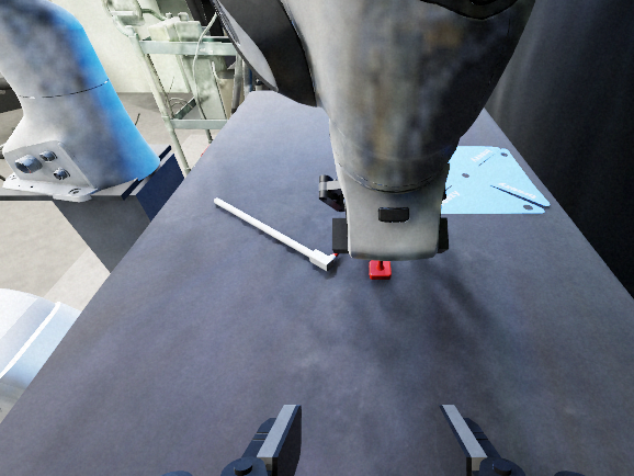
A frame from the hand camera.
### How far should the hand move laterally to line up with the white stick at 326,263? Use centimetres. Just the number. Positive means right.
-4.4

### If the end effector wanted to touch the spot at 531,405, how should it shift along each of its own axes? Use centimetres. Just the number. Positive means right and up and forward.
(+14.3, -5.6, +14.2)

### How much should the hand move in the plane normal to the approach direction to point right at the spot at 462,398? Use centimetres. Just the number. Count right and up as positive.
(+8.5, -5.3)

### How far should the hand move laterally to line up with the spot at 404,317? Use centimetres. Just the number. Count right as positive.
+4.3

